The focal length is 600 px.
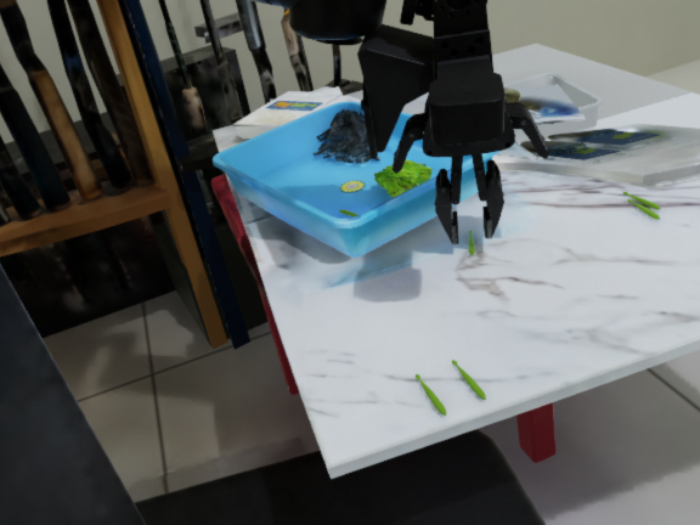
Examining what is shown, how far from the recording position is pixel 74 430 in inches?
10.67

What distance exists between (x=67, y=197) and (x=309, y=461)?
0.696 m

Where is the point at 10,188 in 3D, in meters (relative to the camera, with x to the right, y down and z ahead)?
(-0.575, -0.125, 0.984)

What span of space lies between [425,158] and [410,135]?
0.243 m

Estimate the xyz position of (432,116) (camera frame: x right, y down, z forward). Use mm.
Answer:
(53, -95, 394)

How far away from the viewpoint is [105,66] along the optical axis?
0.954 m

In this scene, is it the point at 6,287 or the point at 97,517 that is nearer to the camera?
the point at 6,287

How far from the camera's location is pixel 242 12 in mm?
961

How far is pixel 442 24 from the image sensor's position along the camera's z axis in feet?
1.412

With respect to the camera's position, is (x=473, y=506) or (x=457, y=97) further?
(x=473, y=506)

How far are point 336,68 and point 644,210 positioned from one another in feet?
2.094

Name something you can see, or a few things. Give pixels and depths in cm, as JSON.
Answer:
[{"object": "fishing rod", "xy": [254, 34], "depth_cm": 98.0}, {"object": "dark rod", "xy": [78, 85], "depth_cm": 96.4}]

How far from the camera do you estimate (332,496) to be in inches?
23.07

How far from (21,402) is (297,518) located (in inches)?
15.75

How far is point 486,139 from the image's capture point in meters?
0.397

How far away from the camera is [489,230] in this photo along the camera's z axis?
563 millimetres

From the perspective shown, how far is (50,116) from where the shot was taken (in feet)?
3.178

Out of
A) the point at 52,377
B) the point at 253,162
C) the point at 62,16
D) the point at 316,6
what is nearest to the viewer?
the point at 52,377
